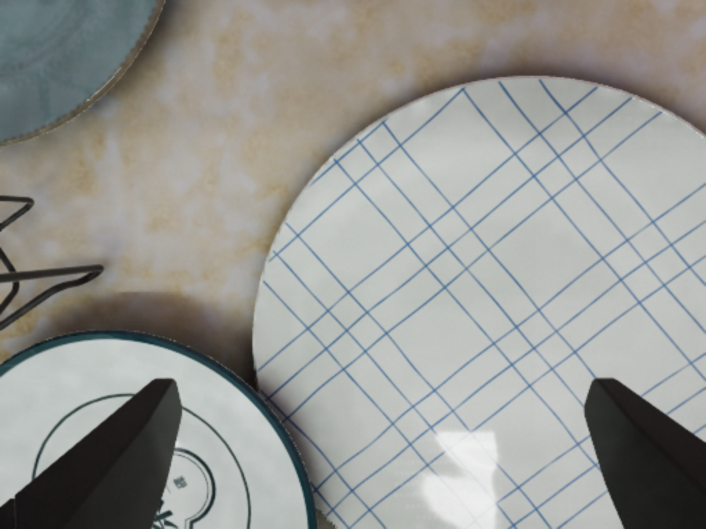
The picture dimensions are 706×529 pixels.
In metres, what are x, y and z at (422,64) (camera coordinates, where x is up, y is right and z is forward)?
(0.096, 0.033, 0.245)

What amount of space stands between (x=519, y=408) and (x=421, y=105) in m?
0.15

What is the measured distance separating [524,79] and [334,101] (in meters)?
0.09

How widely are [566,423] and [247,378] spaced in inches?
6.37

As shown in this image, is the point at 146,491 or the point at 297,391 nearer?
the point at 146,491

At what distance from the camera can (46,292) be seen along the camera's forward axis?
0.811 feet

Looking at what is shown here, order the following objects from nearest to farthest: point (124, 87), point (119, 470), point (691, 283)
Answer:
1. point (119, 470)
2. point (691, 283)
3. point (124, 87)

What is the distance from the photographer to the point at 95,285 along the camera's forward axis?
0.894ft

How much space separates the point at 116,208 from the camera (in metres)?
0.27

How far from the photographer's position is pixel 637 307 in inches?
9.48

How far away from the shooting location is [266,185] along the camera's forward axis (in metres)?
0.26

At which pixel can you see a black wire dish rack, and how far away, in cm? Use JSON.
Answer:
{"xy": [33, 273], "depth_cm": 21.1}

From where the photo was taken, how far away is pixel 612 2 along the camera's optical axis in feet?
0.77

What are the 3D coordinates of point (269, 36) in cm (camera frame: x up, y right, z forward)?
(11.1, -4.1, 25.0)

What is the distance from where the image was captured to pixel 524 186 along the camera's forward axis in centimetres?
23.9

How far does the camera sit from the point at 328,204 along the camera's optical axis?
0.24 metres

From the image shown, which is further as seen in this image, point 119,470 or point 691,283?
point 691,283

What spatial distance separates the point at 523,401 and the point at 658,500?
0.17 metres
